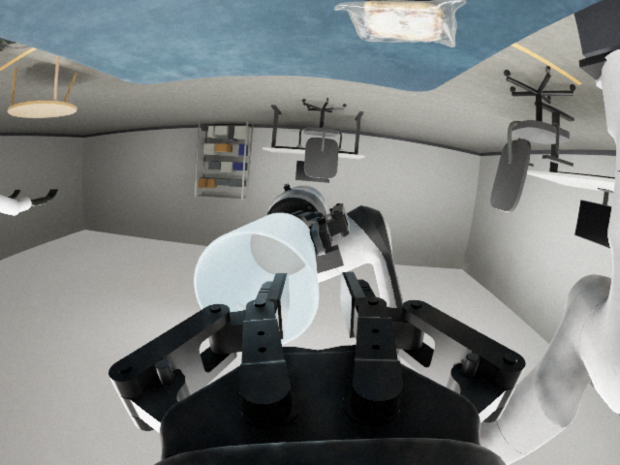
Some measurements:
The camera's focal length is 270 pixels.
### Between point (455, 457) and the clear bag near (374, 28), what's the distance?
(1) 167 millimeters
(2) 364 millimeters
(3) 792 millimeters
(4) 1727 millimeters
(2)

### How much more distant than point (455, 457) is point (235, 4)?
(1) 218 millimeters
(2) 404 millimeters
(1)

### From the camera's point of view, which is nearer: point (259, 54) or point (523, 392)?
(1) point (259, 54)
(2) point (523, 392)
(2)

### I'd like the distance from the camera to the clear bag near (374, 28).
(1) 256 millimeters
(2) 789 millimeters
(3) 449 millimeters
(1)

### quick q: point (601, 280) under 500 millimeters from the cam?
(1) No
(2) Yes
(2)

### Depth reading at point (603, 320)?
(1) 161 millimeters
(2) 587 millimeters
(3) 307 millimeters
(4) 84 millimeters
(1)

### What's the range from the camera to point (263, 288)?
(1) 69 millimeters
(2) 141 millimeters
(2)

